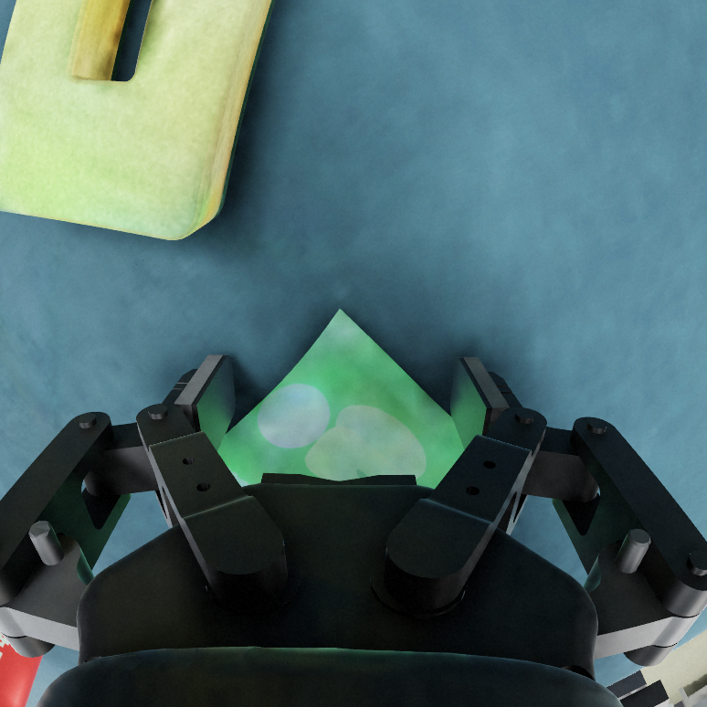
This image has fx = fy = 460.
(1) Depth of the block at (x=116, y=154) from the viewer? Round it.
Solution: 9 cm
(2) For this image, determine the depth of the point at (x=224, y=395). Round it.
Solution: 14 cm
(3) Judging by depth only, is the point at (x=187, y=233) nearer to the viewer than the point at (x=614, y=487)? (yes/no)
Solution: no
